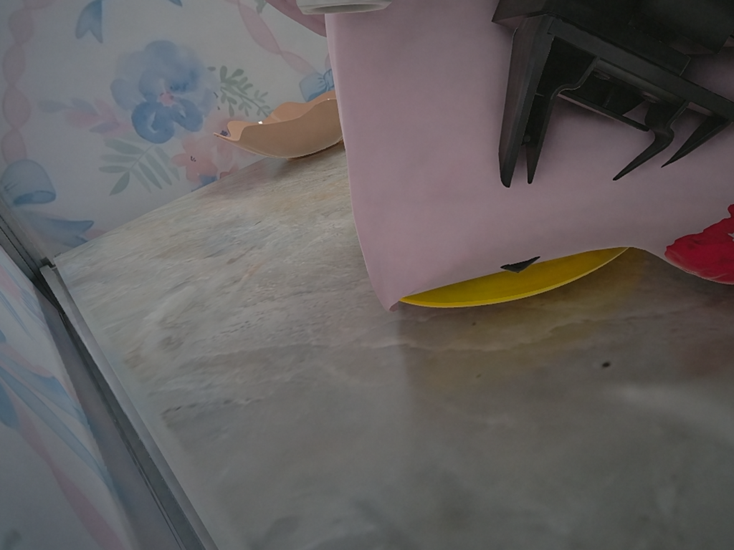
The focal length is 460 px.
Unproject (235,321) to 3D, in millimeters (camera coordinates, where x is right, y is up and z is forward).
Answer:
(-79, -28, 279)

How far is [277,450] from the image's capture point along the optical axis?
0.174m

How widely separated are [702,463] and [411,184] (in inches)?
4.76

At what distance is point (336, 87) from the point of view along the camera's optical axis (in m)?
0.209

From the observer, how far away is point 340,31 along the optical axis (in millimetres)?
193

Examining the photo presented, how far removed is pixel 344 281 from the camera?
28.0 centimetres

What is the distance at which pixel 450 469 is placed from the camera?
14.4 cm

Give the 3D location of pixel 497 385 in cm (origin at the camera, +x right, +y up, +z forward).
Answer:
(4.7, -4.0, 16.8)

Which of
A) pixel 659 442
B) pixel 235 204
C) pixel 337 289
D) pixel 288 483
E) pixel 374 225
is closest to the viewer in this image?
pixel 659 442

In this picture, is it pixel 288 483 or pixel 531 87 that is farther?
pixel 288 483

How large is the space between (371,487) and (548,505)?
5.3 centimetres

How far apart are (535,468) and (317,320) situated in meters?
0.141

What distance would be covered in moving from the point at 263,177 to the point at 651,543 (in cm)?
59.1

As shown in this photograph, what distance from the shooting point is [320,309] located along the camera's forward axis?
25.8cm

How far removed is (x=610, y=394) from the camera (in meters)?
0.149

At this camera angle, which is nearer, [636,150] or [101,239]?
[636,150]

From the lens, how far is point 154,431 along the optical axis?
20.9 centimetres

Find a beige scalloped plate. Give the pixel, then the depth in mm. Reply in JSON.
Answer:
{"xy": [289, 139], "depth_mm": 595}
